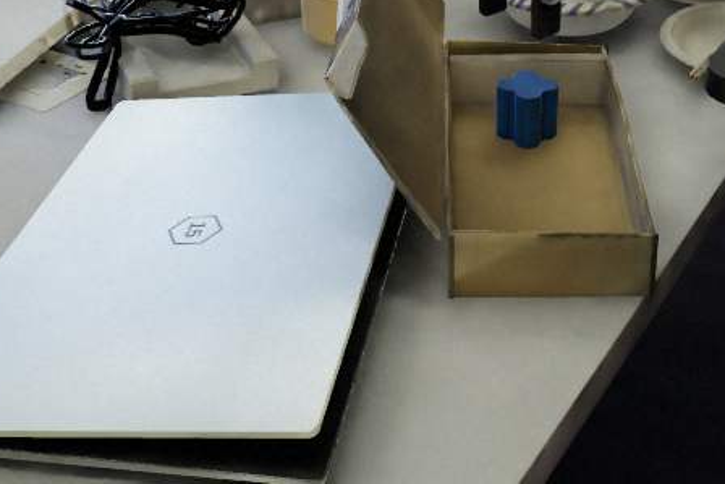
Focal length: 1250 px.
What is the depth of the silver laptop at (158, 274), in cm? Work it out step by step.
Physical size ≈ 22.4 cm
Opposite edges: (0, 259), (380, 295)
Apparent size = √((380 − 0)² + (295 − 259)²) = 382 px
Distance = focal length × physical size ÷ apparent size = 1250 × 22.4 ÷ 382 = 73.3 cm
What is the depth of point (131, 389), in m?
0.617
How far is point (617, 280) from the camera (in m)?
0.729
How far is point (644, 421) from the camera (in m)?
1.728
